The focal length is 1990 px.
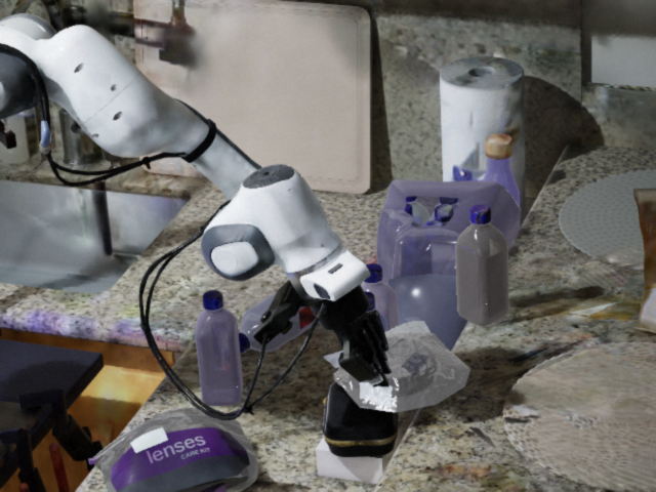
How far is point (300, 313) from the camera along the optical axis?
3.170 meters

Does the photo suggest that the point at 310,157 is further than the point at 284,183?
Yes

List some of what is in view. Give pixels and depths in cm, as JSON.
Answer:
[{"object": "bottle", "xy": [481, 253], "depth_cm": 289.0}]

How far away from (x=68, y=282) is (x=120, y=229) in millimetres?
164

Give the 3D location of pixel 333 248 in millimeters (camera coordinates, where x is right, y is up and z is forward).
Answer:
(7, -3, 2647)

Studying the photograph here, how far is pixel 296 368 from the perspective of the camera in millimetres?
3100

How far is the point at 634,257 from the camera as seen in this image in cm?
310.8

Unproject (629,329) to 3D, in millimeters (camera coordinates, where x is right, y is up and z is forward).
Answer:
(443, -123, 2923)

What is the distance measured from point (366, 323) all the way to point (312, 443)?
27.6 cm

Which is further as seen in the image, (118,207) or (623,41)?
(118,207)

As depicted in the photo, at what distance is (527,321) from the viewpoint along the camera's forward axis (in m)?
2.960

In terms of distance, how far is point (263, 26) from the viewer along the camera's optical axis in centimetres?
358.5

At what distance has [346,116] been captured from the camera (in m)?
3.588

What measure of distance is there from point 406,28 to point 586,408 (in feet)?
3.331

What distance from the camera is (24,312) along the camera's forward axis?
10.858ft

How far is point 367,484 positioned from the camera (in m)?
2.808

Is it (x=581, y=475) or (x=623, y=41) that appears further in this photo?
(x=623, y=41)

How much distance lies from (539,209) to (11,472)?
3.163 feet
